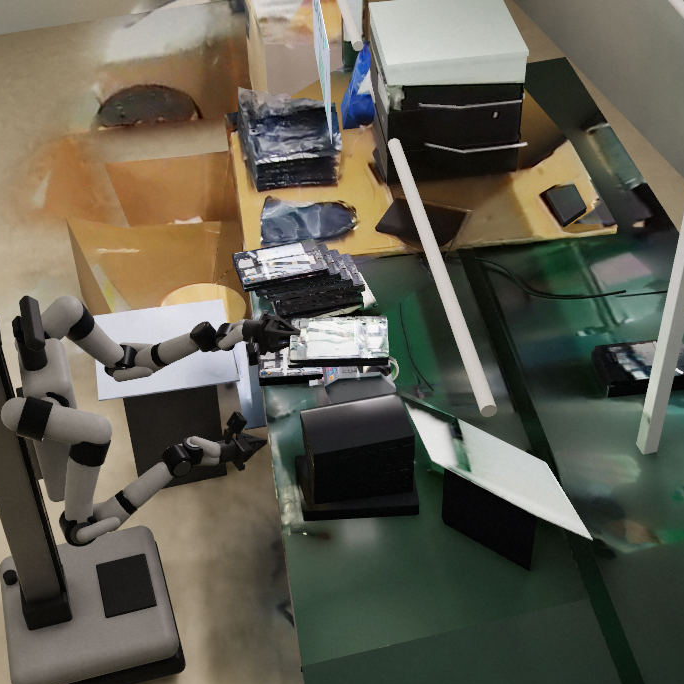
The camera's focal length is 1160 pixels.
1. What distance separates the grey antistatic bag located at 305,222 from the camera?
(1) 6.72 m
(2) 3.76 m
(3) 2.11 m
2
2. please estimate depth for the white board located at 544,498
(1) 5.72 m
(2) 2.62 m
2
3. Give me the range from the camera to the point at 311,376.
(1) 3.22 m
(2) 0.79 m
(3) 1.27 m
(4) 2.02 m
1
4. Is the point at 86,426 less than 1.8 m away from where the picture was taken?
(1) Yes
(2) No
2
